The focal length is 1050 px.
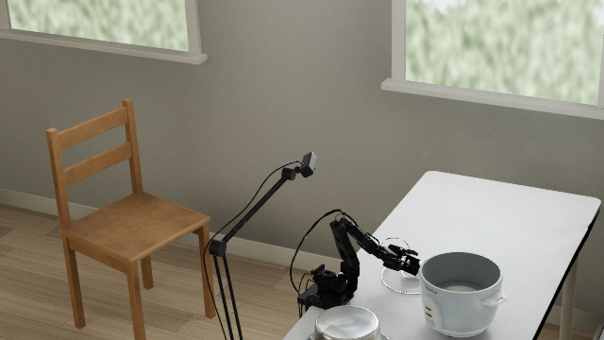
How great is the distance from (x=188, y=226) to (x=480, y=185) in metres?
1.133

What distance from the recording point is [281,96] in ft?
14.043

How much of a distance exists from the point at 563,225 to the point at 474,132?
2.371 ft

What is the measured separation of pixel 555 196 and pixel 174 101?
177.0 cm

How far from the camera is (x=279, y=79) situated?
167.38 inches

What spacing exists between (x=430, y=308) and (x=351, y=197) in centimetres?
161.4

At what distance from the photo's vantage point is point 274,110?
4325mm

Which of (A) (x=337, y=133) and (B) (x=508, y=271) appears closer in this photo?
(B) (x=508, y=271)

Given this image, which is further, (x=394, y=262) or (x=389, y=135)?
(x=389, y=135)

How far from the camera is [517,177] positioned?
12.980 feet

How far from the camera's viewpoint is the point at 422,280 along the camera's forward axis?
275.4cm

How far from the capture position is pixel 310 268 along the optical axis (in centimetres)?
455.7

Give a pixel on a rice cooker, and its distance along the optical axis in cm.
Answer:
[471, 303], 269.5 cm

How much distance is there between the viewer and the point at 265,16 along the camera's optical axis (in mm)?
4162

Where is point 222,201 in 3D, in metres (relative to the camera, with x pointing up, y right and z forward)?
(-0.139, -0.351, 4.640)

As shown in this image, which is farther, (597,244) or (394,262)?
(597,244)

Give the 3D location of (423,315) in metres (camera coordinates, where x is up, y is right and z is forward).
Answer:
(-0.401, 0.333, 2.898)

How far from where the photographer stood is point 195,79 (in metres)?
4.437
